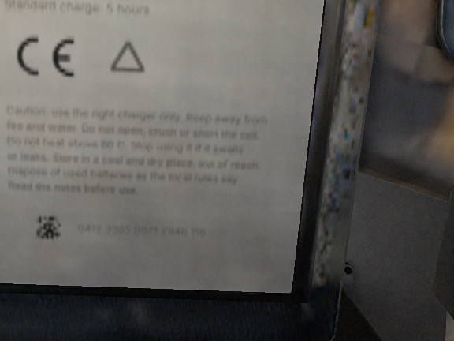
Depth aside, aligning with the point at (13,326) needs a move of 2.2 cm to the left and 3.0 cm down.
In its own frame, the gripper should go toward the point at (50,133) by 1.4 cm to the left and 0.5 cm up.
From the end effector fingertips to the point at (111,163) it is 2.0 cm.
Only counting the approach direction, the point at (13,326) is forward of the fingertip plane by 1.7 cm.
